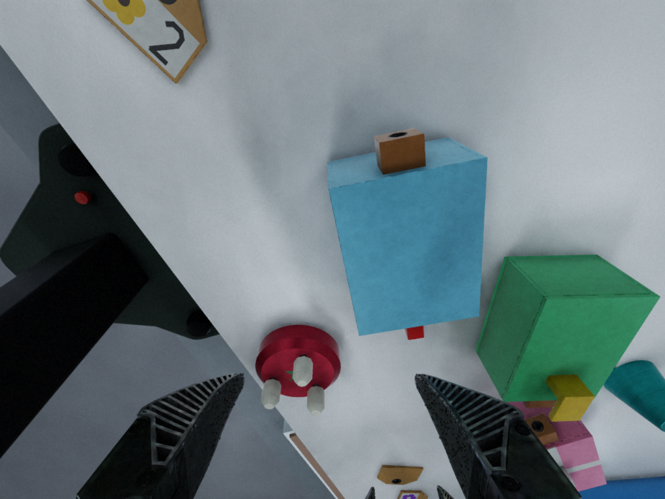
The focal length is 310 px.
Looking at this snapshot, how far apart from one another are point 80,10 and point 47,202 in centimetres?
73.1

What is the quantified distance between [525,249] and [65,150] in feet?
2.57

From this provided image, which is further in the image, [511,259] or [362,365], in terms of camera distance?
[362,365]

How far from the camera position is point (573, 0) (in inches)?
6.52

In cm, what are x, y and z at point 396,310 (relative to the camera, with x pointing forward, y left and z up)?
(19.7, -4.1, -3.8)

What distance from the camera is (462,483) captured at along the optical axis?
0.401 feet

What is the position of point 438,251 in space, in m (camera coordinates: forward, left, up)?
(0.176, -0.060, -0.001)

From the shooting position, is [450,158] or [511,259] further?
[511,259]

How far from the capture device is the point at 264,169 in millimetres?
205

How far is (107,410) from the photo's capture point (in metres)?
1.55

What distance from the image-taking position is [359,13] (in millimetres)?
166

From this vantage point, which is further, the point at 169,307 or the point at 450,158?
the point at 169,307

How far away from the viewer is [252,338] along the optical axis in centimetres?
28.0

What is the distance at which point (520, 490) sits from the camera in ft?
0.32

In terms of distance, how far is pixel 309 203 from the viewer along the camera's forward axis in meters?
0.22

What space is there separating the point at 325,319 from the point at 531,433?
0.572 ft

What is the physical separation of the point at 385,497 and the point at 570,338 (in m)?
0.37
